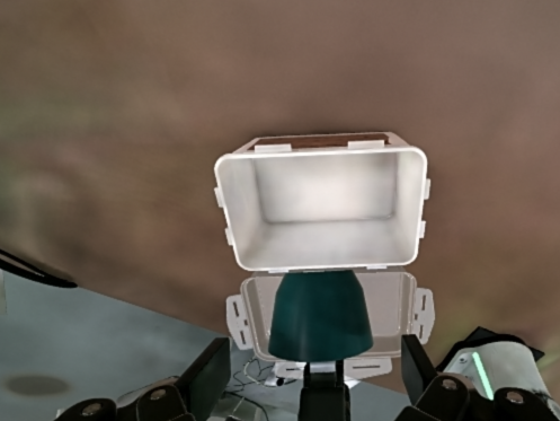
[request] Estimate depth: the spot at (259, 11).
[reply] 32 cm
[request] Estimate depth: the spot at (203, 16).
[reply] 34 cm
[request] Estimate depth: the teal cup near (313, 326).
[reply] 15 cm
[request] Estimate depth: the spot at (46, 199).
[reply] 50 cm
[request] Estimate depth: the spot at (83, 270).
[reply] 56 cm
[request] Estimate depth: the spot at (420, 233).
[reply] 30 cm
